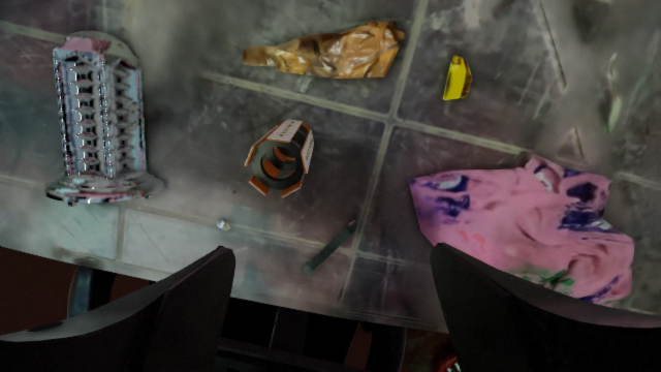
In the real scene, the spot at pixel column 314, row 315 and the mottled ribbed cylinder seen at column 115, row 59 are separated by 63.0cm, point to point.
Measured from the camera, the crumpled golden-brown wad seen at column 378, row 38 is 27.6cm away.
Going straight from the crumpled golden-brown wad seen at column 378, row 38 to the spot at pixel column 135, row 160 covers 24.3cm.
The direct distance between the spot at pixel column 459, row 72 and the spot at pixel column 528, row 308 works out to 25.6cm.
